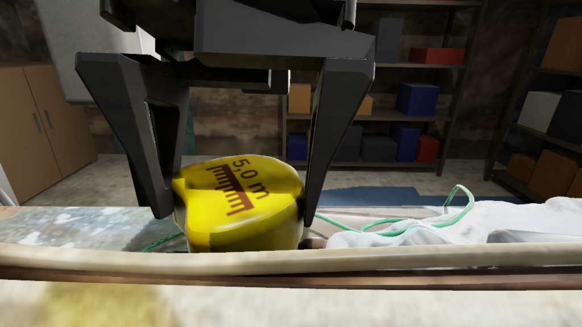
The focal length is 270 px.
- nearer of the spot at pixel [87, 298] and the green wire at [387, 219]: spot at pixel [87, 298]
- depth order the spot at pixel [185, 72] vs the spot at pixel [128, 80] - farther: spot at pixel [185, 72]
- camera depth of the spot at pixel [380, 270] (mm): 96
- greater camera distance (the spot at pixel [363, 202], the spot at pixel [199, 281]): spot at pixel [363, 202]
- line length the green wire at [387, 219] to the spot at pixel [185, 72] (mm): 161
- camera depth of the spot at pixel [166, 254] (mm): 94
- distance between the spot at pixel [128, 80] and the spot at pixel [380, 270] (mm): 121
